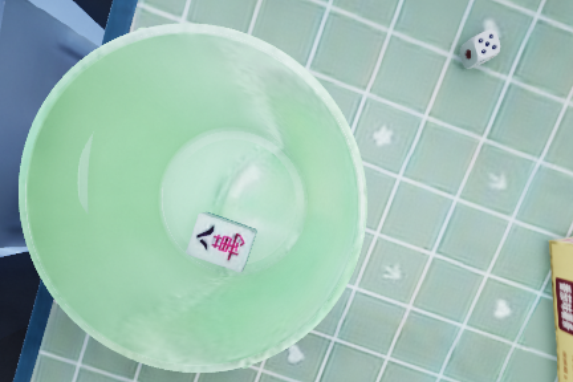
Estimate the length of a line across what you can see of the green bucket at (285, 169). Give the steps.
Real span ≈ 14.8 cm
Endpoints: (67, 72), (318, 323)
Apparent span = √((318 − 67)² + (323 − 72)²) = 355 px
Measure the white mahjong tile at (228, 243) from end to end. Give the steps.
Real span ≈ 4.4 cm
Endpoints: (192, 231), (250, 251)
Apparent span = √((250 − 192)² + (251 − 231)²) = 61 px
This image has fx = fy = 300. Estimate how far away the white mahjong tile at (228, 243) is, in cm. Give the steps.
Distance from the camera = focal length × real span / apparent span = 300 × 4.4 / 61 = 21.6 cm
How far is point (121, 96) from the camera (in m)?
0.144
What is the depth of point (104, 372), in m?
0.255
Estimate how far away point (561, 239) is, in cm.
23.8
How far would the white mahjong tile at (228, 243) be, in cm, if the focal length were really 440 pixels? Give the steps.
Distance from the camera = focal length × real span / apparent span = 440 × 4.4 / 61 = 31.7 cm
